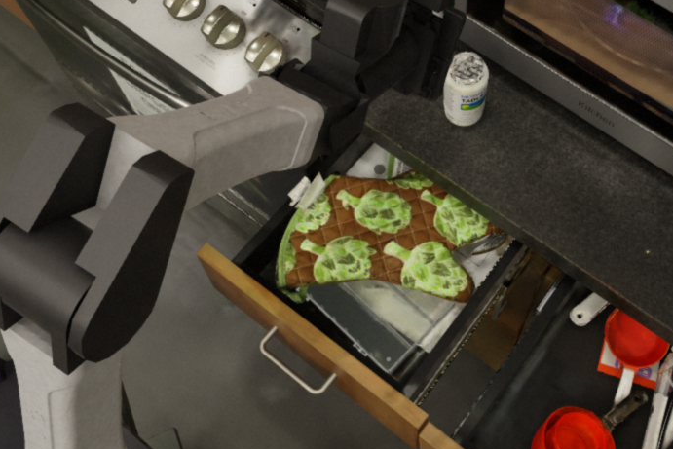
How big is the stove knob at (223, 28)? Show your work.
Physical span: about 5.2 cm
Endpoints: (209, 14), (239, 44)
Span in the image = sqrt((239 - 209)^2 + (44 - 14)^2) = 42 px
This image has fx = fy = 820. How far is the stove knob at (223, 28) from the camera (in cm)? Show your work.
Depth = focal length * physical span / span in the image = 820 * 5.2 / 42 = 101.5 cm
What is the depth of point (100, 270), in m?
0.46
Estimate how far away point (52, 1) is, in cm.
138.5
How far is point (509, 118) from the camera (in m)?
1.05
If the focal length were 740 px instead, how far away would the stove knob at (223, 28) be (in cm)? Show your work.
Depth = focal length * physical span / span in the image = 740 * 5.2 / 42 = 91.6 cm
